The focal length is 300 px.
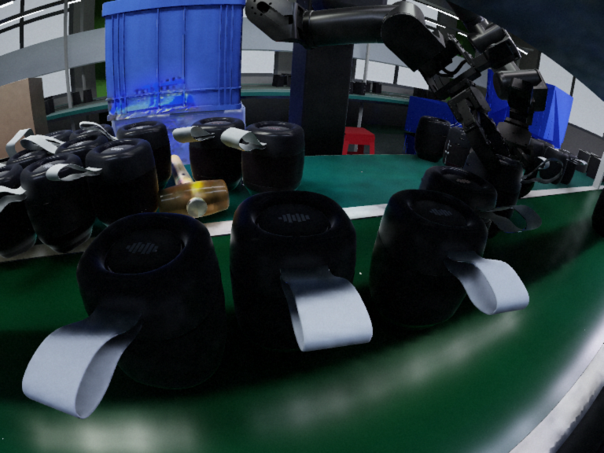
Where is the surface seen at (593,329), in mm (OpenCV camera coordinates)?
(467, 164, 298)

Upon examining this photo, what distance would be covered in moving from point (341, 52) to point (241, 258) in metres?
0.791

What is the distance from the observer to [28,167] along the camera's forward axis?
0.328m

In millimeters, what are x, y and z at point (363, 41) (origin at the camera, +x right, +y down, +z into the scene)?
(113, -339, 470)

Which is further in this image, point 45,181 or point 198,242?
point 45,181

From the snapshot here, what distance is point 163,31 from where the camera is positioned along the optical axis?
2.521ft

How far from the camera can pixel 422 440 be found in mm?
206

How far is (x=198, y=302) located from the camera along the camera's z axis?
19.0 cm

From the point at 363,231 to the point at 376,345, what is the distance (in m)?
0.242

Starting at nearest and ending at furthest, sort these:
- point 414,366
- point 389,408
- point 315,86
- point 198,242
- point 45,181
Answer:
point 198,242 → point 389,408 → point 414,366 → point 45,181 → point 315,86

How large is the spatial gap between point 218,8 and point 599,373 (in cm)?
127.2

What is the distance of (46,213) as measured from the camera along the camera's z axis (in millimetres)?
325

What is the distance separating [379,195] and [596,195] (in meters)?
1.307

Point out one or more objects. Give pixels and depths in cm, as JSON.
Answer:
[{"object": "black speaker", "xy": [415, 285], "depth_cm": 26.7}]

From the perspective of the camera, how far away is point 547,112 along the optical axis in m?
1.456

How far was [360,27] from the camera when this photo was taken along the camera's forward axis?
44.0 centimetres

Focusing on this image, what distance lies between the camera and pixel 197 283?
0.188 m

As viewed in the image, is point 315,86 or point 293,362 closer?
point 293,362
